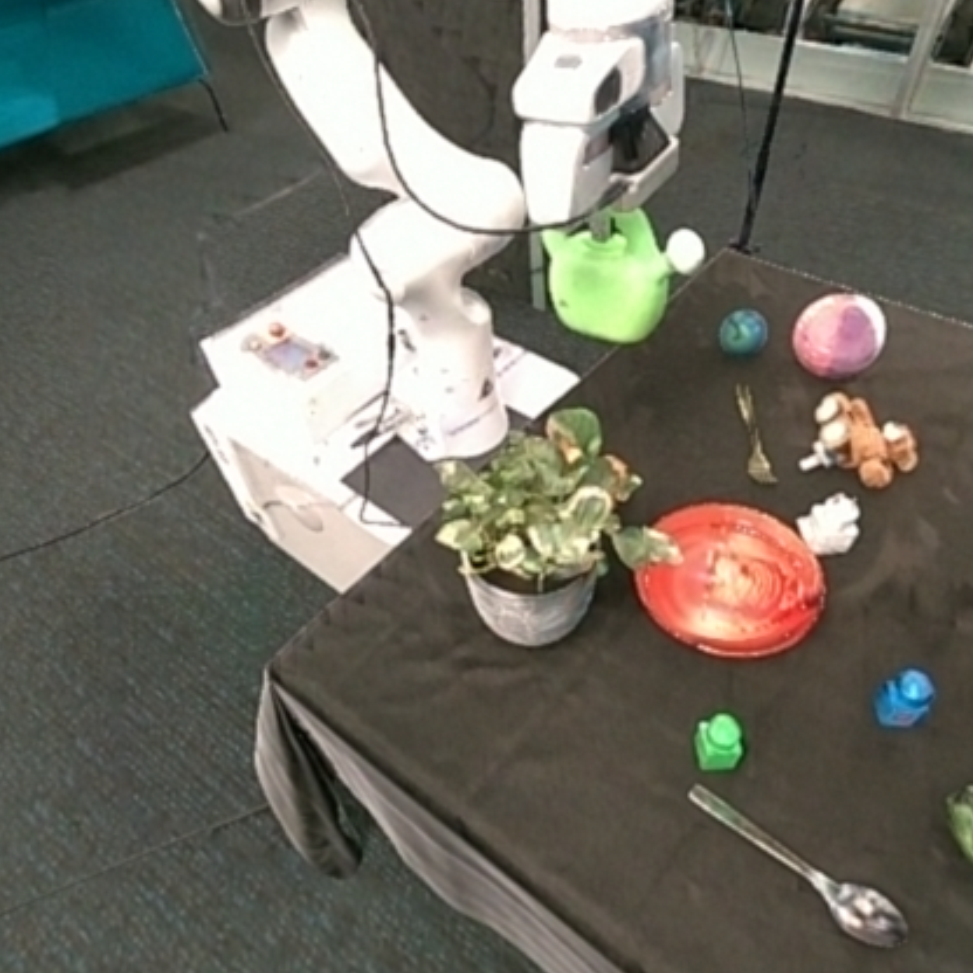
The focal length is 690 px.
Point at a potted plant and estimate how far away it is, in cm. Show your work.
Position in the image: (532, 599)
Endpoints: (460, 572), (633, 471)
Size in the image = sqrt((633 - 460)**2 + (572 - 471)**2) = 200 px
Physical size ~ 18.2 cm
Distance = focal length * physical size / size in the image = 690 * 18.2 / 200 = 62.8 cm
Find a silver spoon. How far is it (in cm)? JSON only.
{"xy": [868, 908], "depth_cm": 56.6}
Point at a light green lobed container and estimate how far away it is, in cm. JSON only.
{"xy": [588, 284], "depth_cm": 64.2}
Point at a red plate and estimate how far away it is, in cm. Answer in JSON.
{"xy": [766, 604], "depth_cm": 74.6}
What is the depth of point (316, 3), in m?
0.77
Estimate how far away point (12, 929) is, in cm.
111.6
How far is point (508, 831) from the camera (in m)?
0.62
